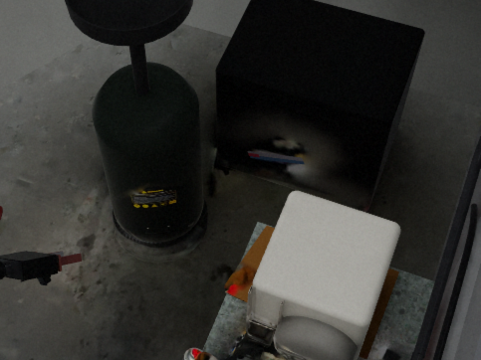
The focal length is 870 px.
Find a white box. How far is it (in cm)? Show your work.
Position in the image: (313, 269)
Edges: (259, 265), (376, 304)
Apparent size = sqrt((376 - 259)^2 + (304 - 265)^2) = 123 px
Physical size: about 31.6 cm
Distance from the camera = focal length * physical size / apparent size = 870 * 31.6 / 123 = 223.5 cm
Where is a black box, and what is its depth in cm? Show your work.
Position in the image: (278, 66)
Edges: (215, 69), (400, 122)
Apparent size = sqrt((400 - 215)^2 + (122 - 69)^2) = 192 px
Physical size: about 72.7 cm
Distance from the camera = focal length * physical size / apparent size = 870 * 72.7 / 192 = 329.4 cm
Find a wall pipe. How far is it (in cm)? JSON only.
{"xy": [470, 179], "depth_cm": 255.1}
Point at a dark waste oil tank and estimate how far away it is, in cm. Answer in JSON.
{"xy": [144, 147], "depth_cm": 295.5}
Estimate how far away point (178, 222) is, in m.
3.42
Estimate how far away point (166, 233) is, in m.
3.46
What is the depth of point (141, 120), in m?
2.93
